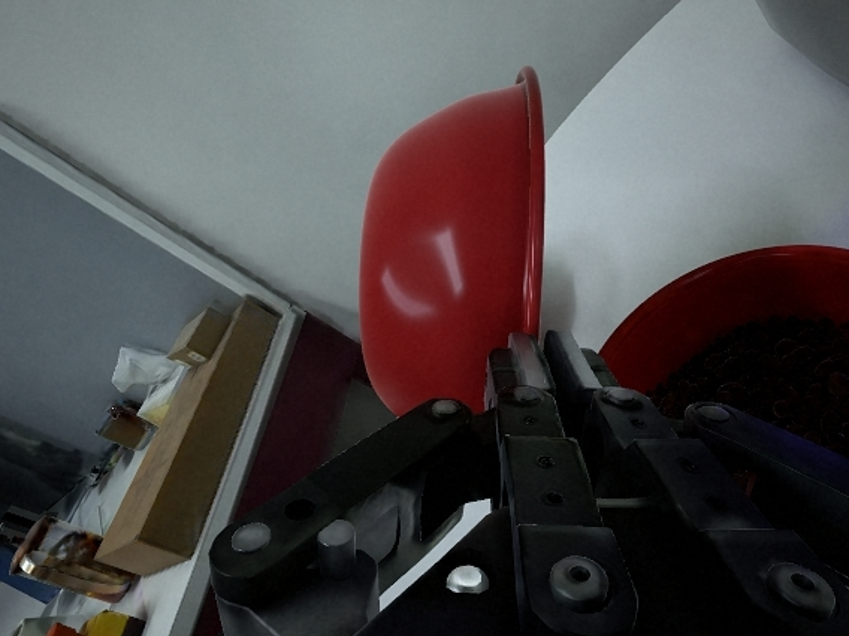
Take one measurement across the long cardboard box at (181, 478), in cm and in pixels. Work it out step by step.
True size ≈ 46.0 cm
Edge pixels: (134, 573), (266, 311)
Size in the image = √((266 − 134)² + (573 − 311)²) = 293 px
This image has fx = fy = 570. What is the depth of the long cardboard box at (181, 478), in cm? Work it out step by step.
Distance from the camera = focal length × true size / size in the image = 570 × 46.0 / 293 = 89.5 cm
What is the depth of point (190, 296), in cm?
107.8
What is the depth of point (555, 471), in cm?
9.1
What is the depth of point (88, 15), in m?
0.742
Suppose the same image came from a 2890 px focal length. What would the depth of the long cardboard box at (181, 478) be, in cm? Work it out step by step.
Distance from the camera = focal length × true size / size in the image = 2890 × 46.0 / 293 = 453.7 cm
